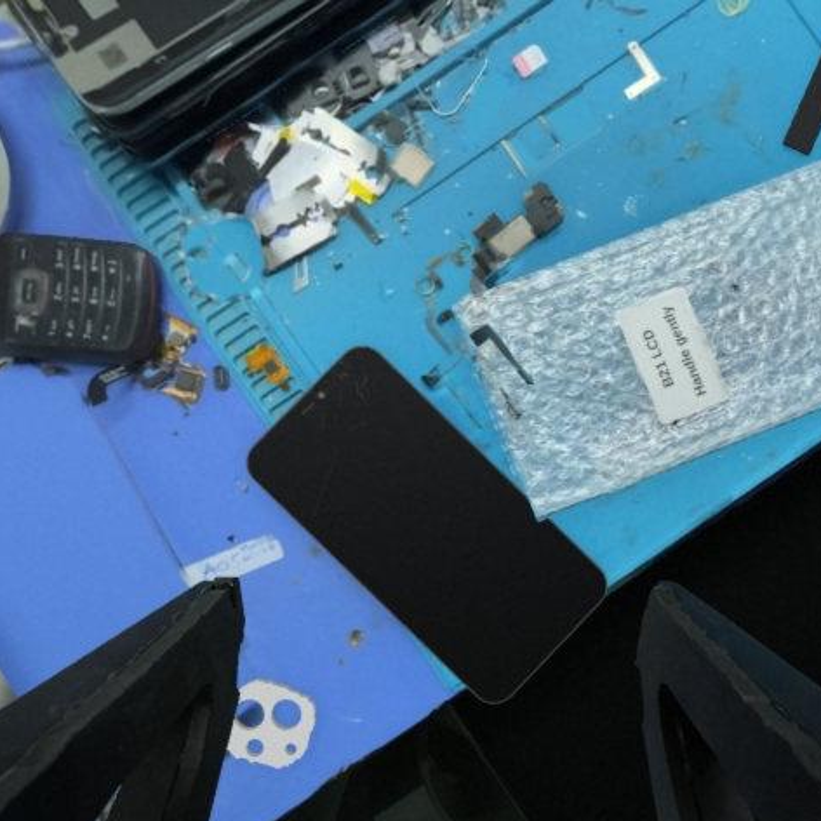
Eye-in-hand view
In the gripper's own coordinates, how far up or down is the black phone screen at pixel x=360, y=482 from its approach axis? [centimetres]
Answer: The gripper's vertical error to the black phone screen at pixel x=360, y=482, expressed in its own frame, is 7.6 centimetres down.
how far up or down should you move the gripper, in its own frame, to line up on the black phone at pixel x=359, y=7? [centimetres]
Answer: In the tool frame, the vertical correction needed to align with the black phone at pixel x=359, y=7 is 9.0 centimetres up.
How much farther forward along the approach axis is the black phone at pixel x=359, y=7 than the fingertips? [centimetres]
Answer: That'd be 21.5 centimetres.
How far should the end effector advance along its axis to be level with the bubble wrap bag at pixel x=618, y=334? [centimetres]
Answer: 17.4 centimetres more.
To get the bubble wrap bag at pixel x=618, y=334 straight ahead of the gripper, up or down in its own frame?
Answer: In the gripper's own frame, pointing straight at the bubble wrap bag at pixel x=618, y=334 requires the gripper to move down.
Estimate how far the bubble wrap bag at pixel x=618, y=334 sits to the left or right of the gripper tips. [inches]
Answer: From here, 2.6 inches to the right.
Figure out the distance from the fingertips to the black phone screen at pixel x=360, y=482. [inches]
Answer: That's about 6.6 inches.
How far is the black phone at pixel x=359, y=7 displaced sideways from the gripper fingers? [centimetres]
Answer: Roughly 3.6 centimetres to the left for the black phone at pixel x=359, y=7.
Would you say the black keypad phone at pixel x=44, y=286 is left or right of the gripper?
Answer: I'd say left.
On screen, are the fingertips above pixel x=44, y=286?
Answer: No.
